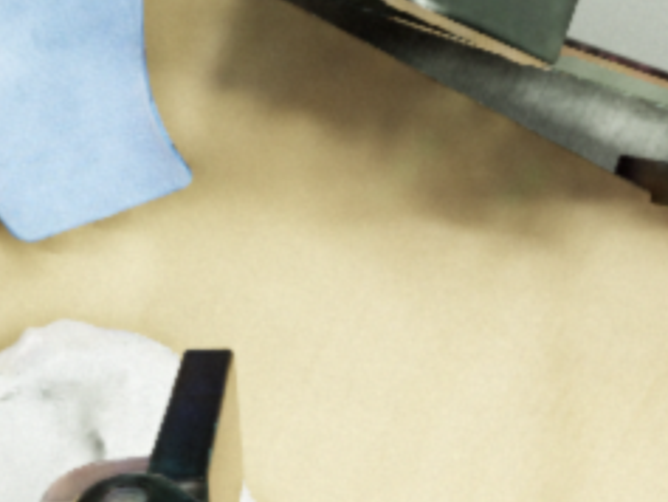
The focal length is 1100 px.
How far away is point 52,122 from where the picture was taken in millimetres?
362

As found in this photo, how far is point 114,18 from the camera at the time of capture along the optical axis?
0.359m

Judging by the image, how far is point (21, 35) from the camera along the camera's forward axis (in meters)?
0.356

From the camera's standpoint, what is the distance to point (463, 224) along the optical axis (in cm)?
40.8

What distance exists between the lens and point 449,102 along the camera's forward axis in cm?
40.0

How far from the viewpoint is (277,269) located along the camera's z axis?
402mm

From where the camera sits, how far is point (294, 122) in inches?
15.49
